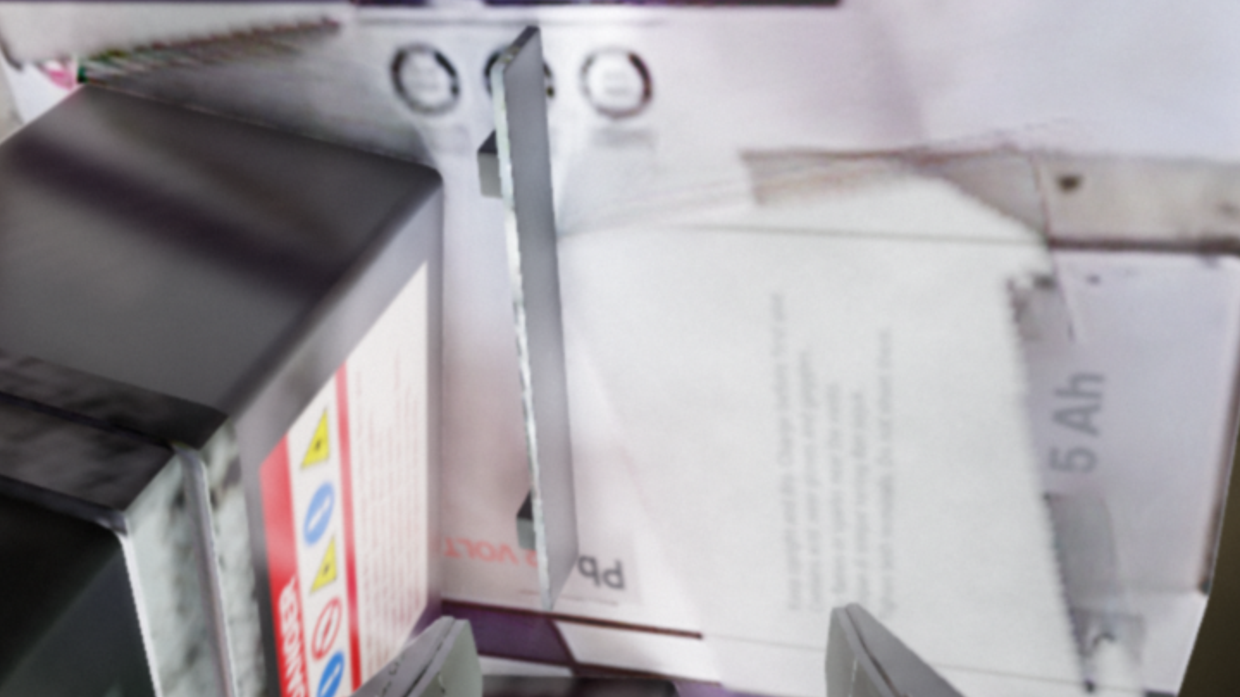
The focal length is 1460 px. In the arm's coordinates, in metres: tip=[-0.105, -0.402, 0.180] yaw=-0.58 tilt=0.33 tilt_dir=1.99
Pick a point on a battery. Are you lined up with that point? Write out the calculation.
Battery: pixel (131, 394)
Where the gripper would land: (833, 145)
Gap right in the image: about -0.077 m
Gap up in the image: about -0.007 m
Image right, in the arm's axes = (cos(yaw), sin(yaw)) = (cos(-0.58), sin(-0.58)) = (0.836, -0.548)
Image up, in the arm's axes = (-sin(yaw), cos(yaw)) = (0.548, 0.836)
Move = gap right * image right + gap up * image up = -0.077 * (0.836, -0.548) + (-0.007) * (0.548, 0.836) = (-0.068, 0.036) m
New position = tip + move = (-0.105, -0.402) + (-0.068, 0.036) = (-0.173, -0.366) m
Length of the move = sqrt((-0.068)^2 + 0.036^2) = 0.077 m
Lined up (within 0.02 m)? 0.077 >= 0.02, so no
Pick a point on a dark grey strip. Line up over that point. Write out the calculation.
Dark grey strip: pixel (520, 73)
Where the gripper would land: (833, 145)
Gap right in the image: about -0.045 m
Gap up in the image: about 0.012 m
Image right, in the arm's axes = (cos(yaw), sin(yaw)) = (cos(-0.58), sin(-0.58)) = (0.836, -0.548)
Image up, in the arm's axes = (-sin(yaw), cos(yaw)) = (0.548, 0.836)
Move = gap right * image right + gap up * image up = -0.045 * (0.836, -0.548) + 0.012 * (0.548, 0.836) = (-0.031, 0.035) m
New position = tip + move = (-0.105, -0.402) + (-0.031, 0.035) = (-0.136, -0.367) m
Length of the move = sqrt((-0.031)^2 + 0.035^2) = 0.047 m
Lined up before moving (within 0.02 m)? 0.047 >= 0.02, so no
